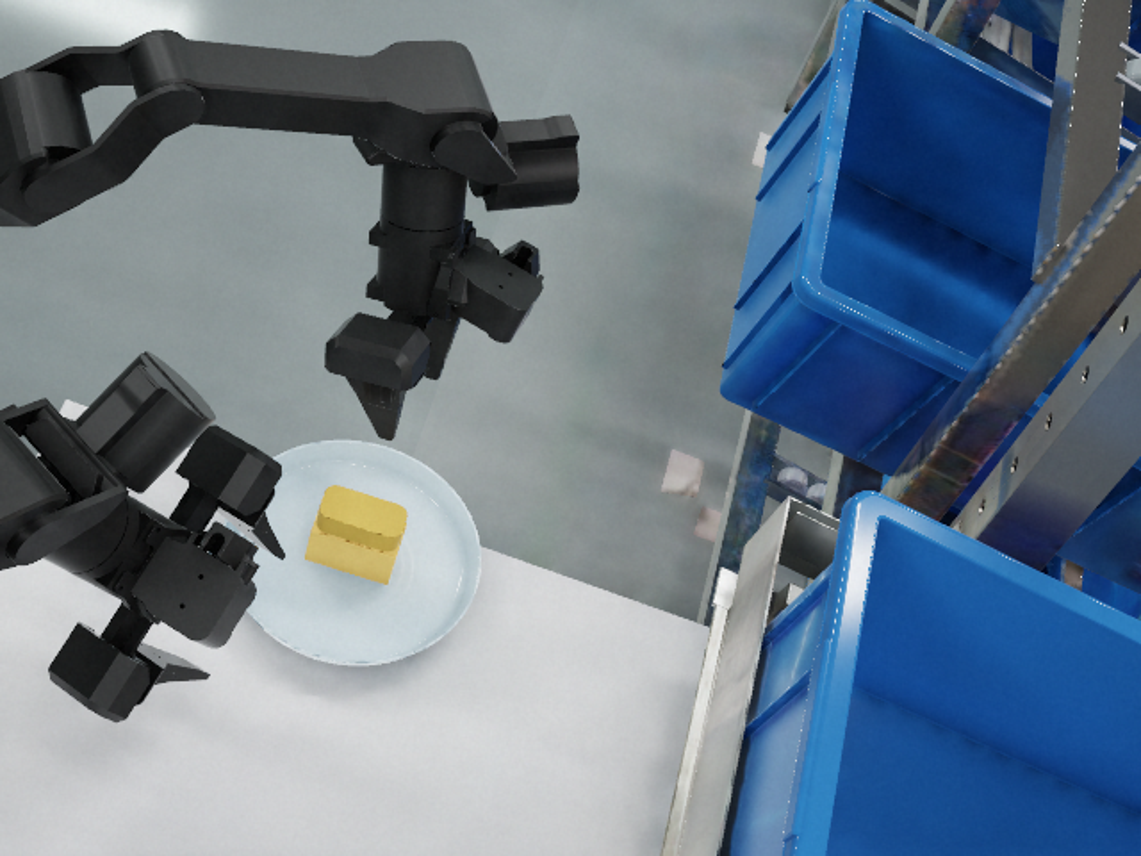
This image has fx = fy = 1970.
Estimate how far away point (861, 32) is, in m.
1.708
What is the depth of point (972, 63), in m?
1.715
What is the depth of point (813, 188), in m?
1.554
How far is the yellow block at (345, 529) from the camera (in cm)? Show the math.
Actual size ≈ 6.0 cm
Endpoints: (315, 520), (398, 546)
Size in the image = √((398 − 315)² + (546 − 520)²) = 87 px
Distance from the camera = focal length × actual size ÷ size in the image = 1970 × 6.0 ÷ 87 = 135.9 cm
